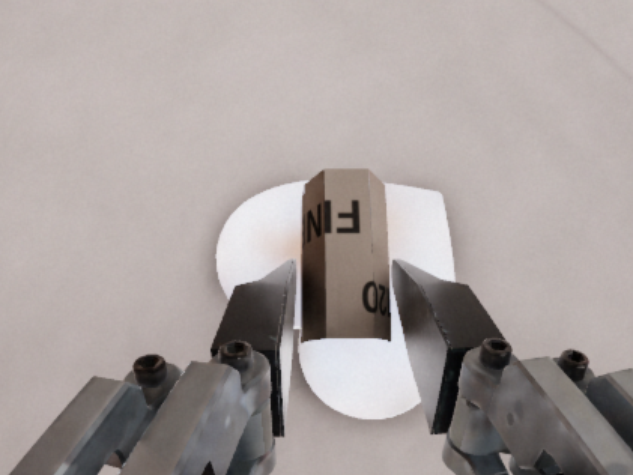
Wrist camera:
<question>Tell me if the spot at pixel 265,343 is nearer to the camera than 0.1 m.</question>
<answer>Yes.</answer>
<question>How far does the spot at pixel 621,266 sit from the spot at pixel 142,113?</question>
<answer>0.213 m.</answer>
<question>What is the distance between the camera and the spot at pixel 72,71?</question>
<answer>0.183 m.</answer>
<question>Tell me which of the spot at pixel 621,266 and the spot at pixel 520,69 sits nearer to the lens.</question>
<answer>The spot at pixel 621,266.</answer>
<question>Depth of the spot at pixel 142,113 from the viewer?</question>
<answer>0.174 m.</answer>
